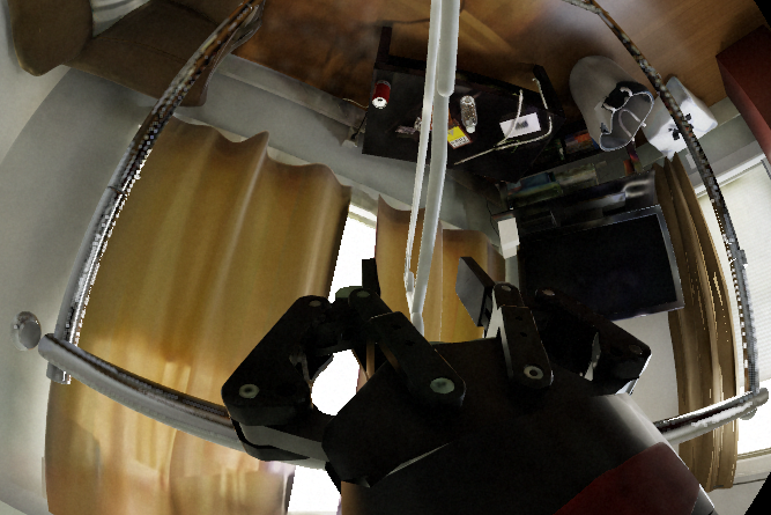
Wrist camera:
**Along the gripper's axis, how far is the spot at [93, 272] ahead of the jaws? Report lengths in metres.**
Close to 0.038 metres.

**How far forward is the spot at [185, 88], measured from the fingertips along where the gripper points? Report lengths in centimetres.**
About 19.0 centimetres, forward only.

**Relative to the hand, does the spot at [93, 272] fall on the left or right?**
Pretty sure it's left.

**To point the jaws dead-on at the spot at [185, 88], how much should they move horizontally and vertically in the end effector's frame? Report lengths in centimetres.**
It's 22.5 centimetres to the left and 14.3 centimetres up in the gripper's frame.

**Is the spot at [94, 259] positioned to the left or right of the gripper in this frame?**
Left, that's it.

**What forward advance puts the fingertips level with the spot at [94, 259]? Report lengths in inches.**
Approximately 1.7 inches.

